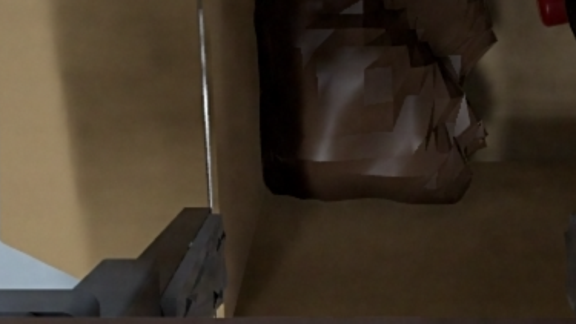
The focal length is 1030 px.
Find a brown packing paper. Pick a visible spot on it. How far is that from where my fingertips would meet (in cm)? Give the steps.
Where the fingertips would meet: at (396, 256), depth ≈ 16.9 cm
Brown packing paper: at (364, 6), depth ≈ 23.5 cm
Ahead = object depth - fingertip depth = 23.5 - 16.9 = 6.6 cm
Right of the fingertips ≈ -0.6 cm
Down from the fingertips ≈ -4.4 cm
Total distance = √(ahead² + right² + down²) = √(6.6² + (-0.6)² + (-4.4)²) = 8.0 cm
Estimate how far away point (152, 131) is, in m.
0.181
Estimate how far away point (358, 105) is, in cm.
23.6
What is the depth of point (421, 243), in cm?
23.2
